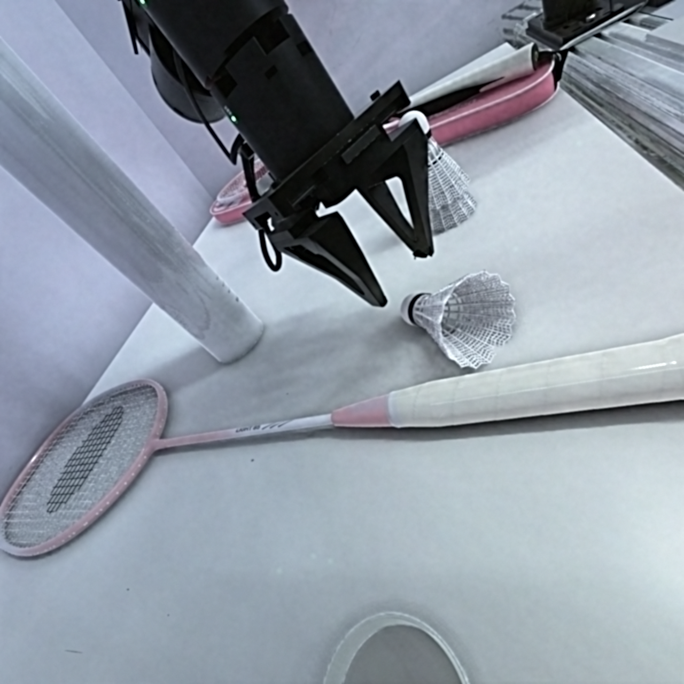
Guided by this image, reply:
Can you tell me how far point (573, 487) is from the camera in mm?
172

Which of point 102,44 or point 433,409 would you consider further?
point 102,44

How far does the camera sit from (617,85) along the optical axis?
371 millimetres

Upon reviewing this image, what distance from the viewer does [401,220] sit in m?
0.259

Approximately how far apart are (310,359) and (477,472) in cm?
17.9

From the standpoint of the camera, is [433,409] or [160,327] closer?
[433,409]

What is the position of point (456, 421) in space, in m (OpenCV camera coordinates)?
(0.065, 0.045, 0.209)

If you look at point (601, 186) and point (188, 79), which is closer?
point (188, 79)

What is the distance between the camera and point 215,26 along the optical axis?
0.532 feet

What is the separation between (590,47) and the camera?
0.453 meters

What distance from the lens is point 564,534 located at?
0.162 metres

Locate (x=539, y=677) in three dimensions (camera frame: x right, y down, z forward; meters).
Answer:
(0.075, 0.126, 0.138)

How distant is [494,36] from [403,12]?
182 millimetres

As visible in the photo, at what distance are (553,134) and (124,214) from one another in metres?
0.423

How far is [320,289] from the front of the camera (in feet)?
1.341

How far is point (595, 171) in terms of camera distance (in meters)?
0.312

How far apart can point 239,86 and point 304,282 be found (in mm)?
270
